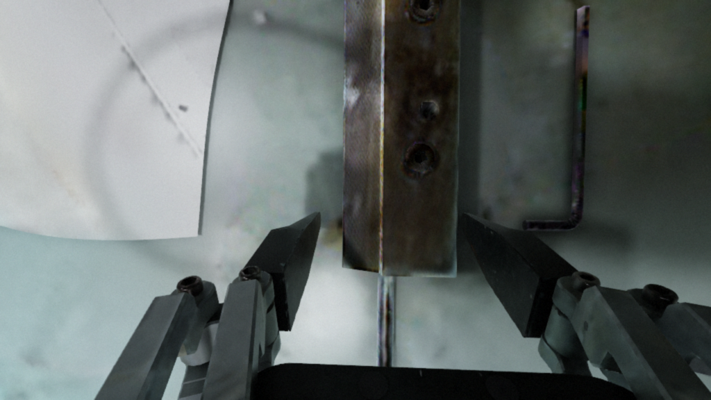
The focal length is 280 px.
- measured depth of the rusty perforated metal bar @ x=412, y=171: 0.106m
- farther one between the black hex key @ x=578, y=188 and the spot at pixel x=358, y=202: the black hex key @ x=578, y=188
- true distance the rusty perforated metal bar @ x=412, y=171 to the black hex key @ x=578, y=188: 0.094m
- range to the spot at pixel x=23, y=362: 0.157m
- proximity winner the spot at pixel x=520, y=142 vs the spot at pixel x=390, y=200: the spot at pixel x=390, y=200
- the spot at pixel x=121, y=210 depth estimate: 0.150m
